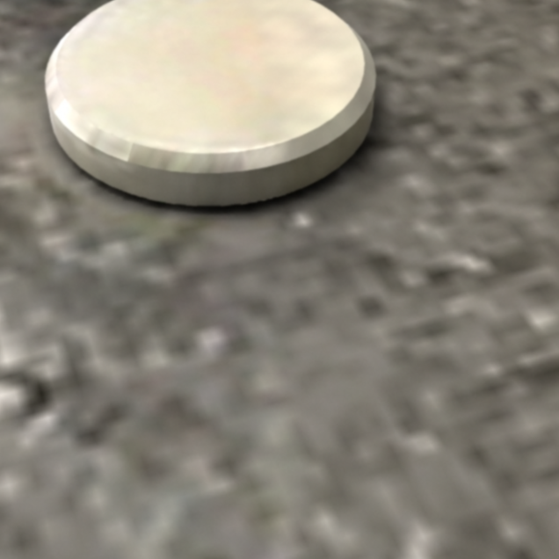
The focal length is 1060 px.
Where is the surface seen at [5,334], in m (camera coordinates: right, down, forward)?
(-0.036, 0.007, 0.140)

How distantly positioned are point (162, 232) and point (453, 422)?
0.170ft

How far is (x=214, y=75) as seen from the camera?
0.17 metres

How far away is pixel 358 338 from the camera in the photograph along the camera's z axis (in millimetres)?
140

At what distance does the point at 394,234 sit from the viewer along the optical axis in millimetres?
155

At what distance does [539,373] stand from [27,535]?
0.07 m

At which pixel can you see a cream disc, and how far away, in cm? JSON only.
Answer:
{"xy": [158, 108], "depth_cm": 16.1}

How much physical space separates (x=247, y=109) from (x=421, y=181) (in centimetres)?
2.9

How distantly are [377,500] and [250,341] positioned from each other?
0.03m

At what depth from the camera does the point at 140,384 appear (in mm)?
134

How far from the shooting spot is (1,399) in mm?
132

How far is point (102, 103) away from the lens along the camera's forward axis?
162 millimetres

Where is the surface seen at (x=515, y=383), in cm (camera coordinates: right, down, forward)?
(3.0, 1.3, 13.5)

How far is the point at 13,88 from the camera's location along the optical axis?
0.595ft

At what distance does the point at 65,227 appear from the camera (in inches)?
6.13

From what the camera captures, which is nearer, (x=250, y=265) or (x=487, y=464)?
(x=487, y=464)
